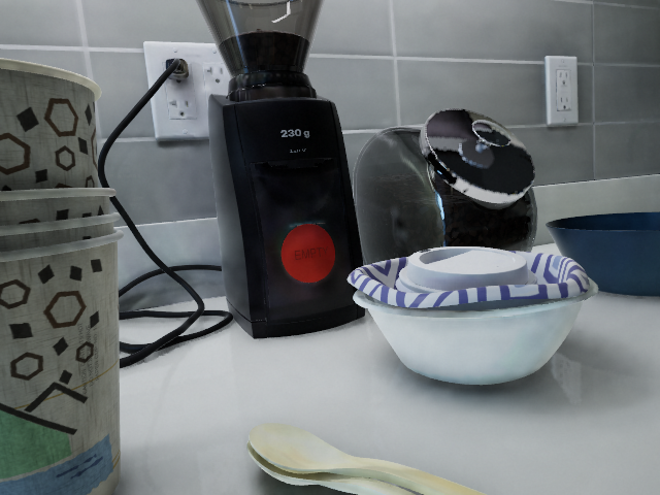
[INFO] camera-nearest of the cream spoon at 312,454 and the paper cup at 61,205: the paper cup
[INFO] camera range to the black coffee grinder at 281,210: 15.0 inches
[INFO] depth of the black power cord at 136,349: 14.9 inches
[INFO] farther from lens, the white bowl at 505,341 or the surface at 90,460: the white bowl at 505,341
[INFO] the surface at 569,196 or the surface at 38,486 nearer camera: the surface at 38,486
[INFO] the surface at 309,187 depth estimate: 15.8 inches
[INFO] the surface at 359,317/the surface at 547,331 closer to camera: the surface at 547,331
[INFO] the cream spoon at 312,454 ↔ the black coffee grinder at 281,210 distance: 8.5 inches
